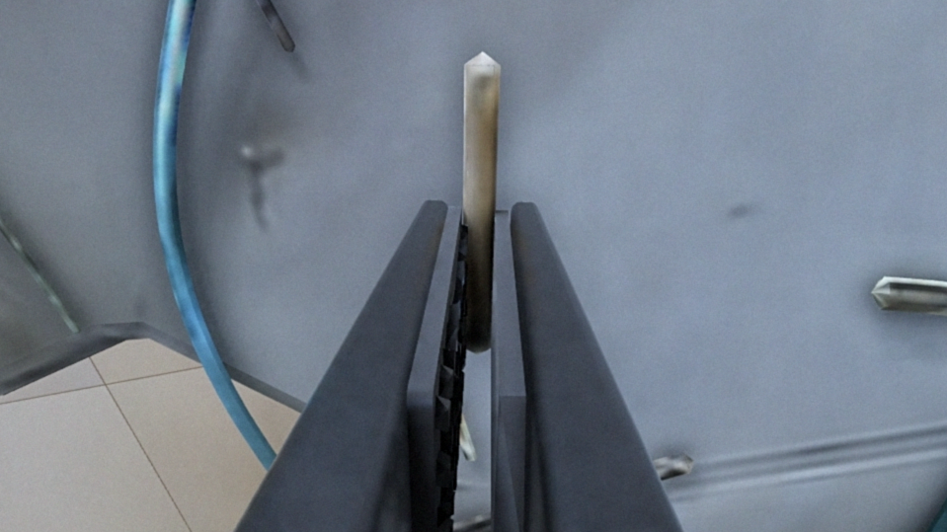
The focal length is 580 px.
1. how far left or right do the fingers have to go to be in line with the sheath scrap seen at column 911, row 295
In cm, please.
right by 9.2 cm
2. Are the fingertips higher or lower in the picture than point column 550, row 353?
higher
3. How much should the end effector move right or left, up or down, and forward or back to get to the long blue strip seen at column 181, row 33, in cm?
left by 5.3 cm, then up by 3.5 cm, then forward by 2.8 cm
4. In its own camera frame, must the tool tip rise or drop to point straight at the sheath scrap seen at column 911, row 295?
down
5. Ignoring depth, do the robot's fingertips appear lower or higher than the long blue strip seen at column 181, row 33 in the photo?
lower
